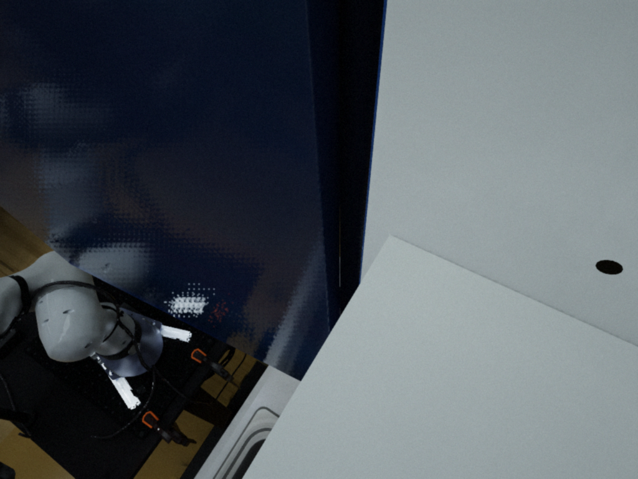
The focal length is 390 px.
**Question:** From this vantage point, how far off is point (597, 267) (cm)? Format: JSON
**Answer:** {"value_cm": 9.2}

**Question:** So how far away from us is point (566, 47) in this picture (cm)? Format: JSON
**Answer:** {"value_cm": 6.2}

**Question:** Give the depth of point (212, 442) relative to the camera. Measure in cm. Format: JSON
**Answer:** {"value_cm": 168.0}

**Question:** Between point (225, 401) and point (212, 442), how far is it (cm)? Format: JSON
**Answer:** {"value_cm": 19.7}

